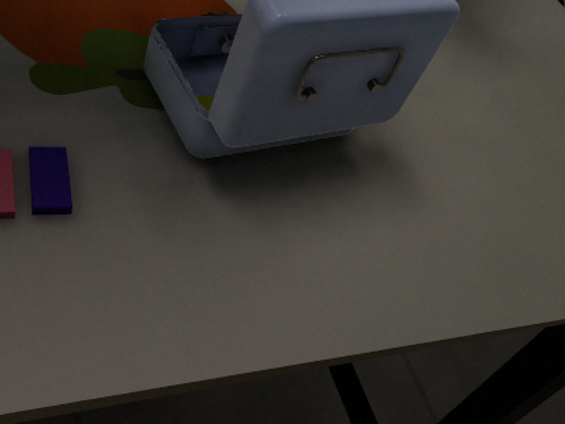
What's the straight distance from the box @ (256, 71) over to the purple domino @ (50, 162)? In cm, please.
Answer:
around 12.9 centimetres
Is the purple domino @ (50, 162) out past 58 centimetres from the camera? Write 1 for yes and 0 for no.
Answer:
0
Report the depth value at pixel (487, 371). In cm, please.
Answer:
around 133.9 centimetres
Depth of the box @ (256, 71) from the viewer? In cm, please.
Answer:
around 33.3 centimetres
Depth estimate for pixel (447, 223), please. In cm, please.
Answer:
around 45.0 centimetres
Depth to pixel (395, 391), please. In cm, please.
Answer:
around 124.7 centimetres
